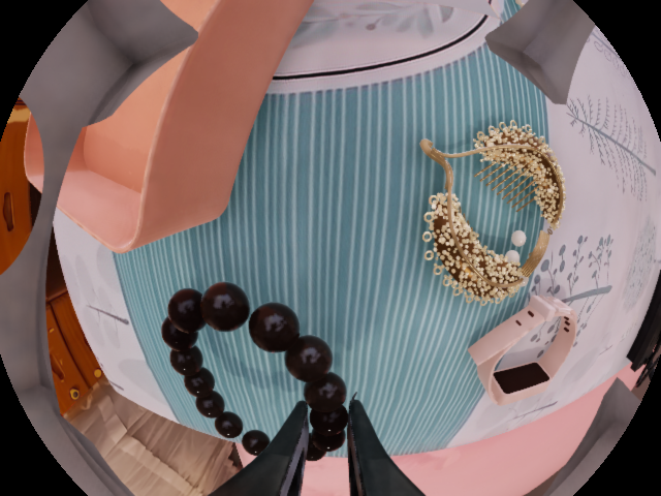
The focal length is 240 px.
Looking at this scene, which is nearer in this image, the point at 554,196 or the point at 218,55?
the point at 218,55

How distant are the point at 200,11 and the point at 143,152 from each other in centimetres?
8.0

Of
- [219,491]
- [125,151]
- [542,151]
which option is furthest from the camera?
[125,151]

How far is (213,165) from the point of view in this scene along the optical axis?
69mm

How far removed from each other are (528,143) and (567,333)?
0.394ft

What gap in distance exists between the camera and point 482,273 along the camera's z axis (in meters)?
0.078

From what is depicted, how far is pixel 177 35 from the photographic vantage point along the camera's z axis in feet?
0.028

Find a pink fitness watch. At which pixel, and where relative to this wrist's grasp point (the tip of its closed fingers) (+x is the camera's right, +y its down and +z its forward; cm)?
(529,381), offset (11.8, 1.2, 0.7)

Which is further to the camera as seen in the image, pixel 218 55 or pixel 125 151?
pixel 125 151

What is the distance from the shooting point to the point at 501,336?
0.303 ft

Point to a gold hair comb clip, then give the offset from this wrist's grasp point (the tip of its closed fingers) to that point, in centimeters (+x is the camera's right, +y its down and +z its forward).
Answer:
(466, 255), offset (5.0, -6.4, -0.7)

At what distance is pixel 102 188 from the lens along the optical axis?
7.7 centimetres

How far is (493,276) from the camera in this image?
0.258 ft

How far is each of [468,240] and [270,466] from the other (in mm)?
97

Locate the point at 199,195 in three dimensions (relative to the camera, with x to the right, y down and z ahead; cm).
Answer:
(-4.2, -1.7, 6.8)

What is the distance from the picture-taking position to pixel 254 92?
71mm

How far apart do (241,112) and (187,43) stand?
0.072 meters

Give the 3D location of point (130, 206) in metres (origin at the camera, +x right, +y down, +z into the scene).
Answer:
(-0.084, -0.018, 0.075)

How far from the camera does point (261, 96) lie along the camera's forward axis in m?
0.077

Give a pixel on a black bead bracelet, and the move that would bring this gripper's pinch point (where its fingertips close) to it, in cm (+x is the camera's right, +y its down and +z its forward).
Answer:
[321, 390], offset (-0.2, -2.1, -1.6)
